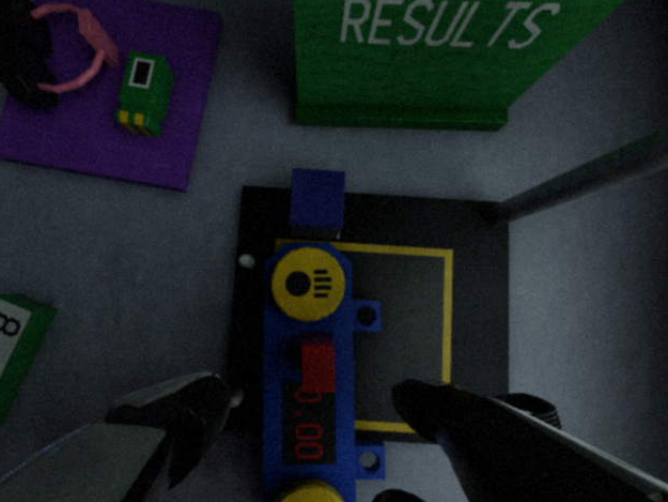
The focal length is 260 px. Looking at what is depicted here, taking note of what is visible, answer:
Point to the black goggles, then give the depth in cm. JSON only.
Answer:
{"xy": [26, 86], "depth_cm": 13.4}

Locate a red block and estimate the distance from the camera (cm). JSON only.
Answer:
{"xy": [317, 347], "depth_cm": 10.6}

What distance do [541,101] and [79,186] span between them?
31.7cm

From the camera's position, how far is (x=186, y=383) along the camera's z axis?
0.085m

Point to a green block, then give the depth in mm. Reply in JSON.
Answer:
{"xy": [151, 81], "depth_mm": 149}

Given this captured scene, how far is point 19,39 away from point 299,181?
18.0cm

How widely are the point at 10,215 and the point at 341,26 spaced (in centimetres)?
22.8

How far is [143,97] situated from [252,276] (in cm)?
12.2

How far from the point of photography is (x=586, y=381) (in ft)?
0.565

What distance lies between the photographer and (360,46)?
0.447 feet

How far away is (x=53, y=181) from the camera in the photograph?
15.3 centimetres

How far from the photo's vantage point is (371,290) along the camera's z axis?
0.160 metres

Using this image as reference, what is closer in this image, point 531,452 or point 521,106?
point 531,452

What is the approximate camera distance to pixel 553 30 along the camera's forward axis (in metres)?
0.136

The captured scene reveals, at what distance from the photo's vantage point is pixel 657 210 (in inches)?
7.79

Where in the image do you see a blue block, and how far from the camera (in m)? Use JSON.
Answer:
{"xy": [311, 206], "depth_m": 0.135}

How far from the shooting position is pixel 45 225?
5.83 inches

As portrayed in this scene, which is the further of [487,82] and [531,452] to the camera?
[487,82]

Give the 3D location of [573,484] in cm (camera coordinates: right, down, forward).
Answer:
(3.8, 3.9, 4.3)

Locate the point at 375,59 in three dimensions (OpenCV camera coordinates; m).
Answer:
(0.019, -0.096, 0.144)

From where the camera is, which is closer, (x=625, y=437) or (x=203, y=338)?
(x=203, y=338)
